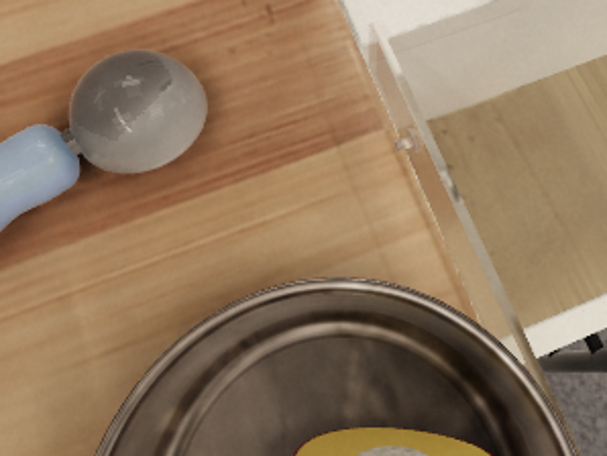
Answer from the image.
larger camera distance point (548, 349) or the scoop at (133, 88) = point (548, 349)
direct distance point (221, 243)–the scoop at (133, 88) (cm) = 4.6
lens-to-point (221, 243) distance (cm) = 16.8
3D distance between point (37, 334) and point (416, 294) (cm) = 9.8
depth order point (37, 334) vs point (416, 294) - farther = point (37, 334)
